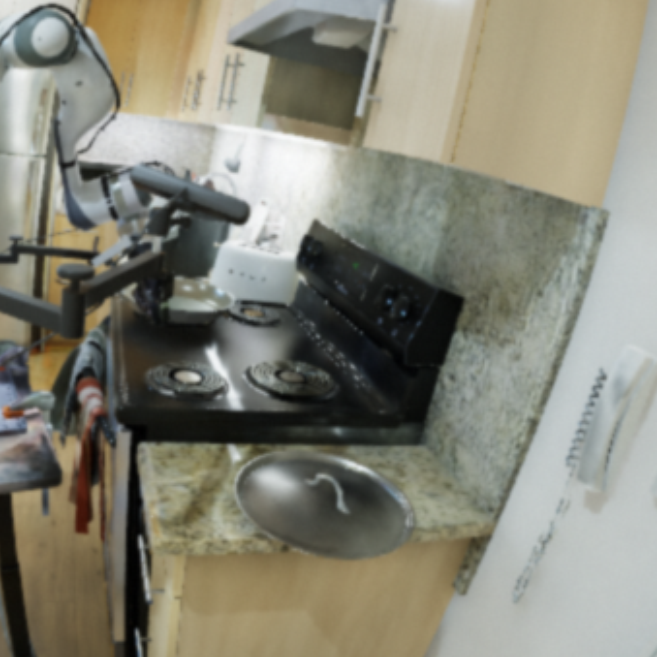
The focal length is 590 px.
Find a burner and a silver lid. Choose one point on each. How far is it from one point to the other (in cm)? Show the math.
Burner: pixel (185, 376), depth ≈ 119.7 cm
Silver lid: pixel (309, 487), depth ≈ 100.8 cm
Gap across the image ≈ 32.0 cm
Depth gap = 119.7 − 100.8 = 18.9 cm
Straight-line distance = √(gap across the image² + depth gap²) = √(32.0² + 18.9²) = 37.2 cm
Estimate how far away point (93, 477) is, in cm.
144.2
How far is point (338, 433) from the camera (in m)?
1.211
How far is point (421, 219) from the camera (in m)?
1.322
